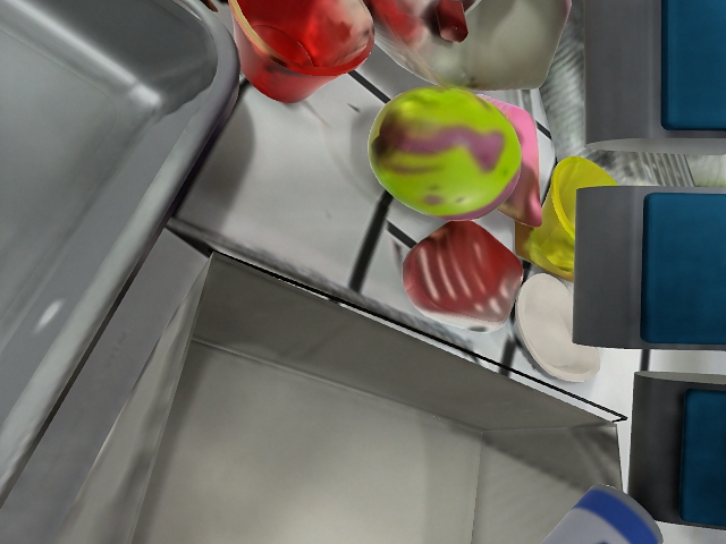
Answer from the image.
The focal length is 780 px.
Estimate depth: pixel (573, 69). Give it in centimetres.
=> 36.8 centimetres.
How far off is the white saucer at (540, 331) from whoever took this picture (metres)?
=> 0.311 metres.
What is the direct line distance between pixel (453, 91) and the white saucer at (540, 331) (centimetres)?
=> 10.1 centimetres.
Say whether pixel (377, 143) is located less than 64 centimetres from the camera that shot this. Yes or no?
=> Yes.
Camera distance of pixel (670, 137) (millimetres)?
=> 110 millimetres.
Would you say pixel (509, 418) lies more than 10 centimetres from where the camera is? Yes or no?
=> Yes.
